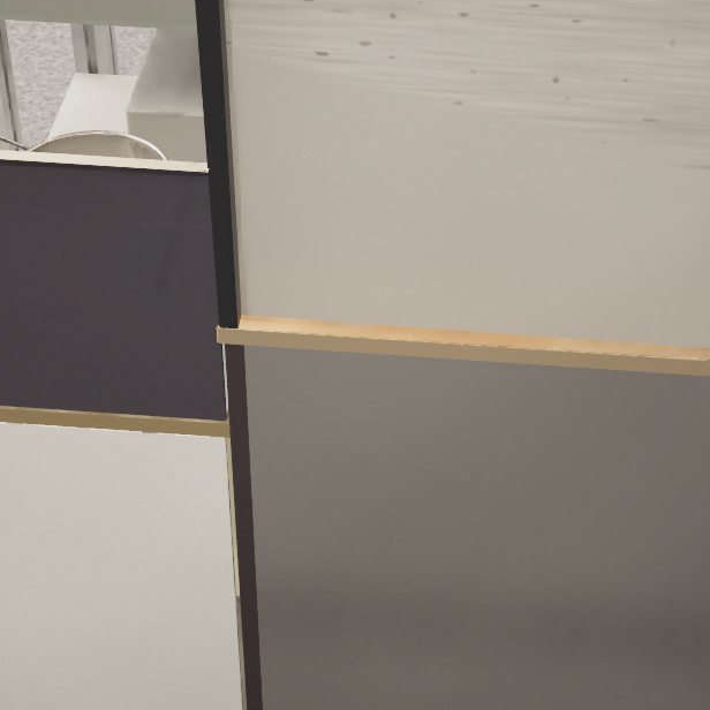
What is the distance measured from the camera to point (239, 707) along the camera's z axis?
1.17 m

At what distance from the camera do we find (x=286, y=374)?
3.125 feet

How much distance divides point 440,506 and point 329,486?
2.78 inches

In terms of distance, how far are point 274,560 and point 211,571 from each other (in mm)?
44

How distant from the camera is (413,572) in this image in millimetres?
1058

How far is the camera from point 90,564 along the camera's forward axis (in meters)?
1.08

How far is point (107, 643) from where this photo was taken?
113.5cm

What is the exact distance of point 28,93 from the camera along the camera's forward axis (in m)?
2.04

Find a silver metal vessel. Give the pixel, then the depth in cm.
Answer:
[115,146], 99.8 cm

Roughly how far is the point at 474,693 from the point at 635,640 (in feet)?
0.41

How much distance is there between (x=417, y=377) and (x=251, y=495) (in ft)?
0.49

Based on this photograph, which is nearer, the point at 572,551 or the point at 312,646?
the point at 572,551

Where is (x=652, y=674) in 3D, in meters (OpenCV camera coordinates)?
(0.202, 0.217, 1.105)

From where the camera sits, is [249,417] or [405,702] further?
[405,702]

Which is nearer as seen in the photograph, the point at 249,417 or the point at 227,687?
the point at 249,417

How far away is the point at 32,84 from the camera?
2.06 m

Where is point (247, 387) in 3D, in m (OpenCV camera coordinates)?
(-0.063, 0.019, 0.963)

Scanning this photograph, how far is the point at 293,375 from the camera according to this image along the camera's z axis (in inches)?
37.51
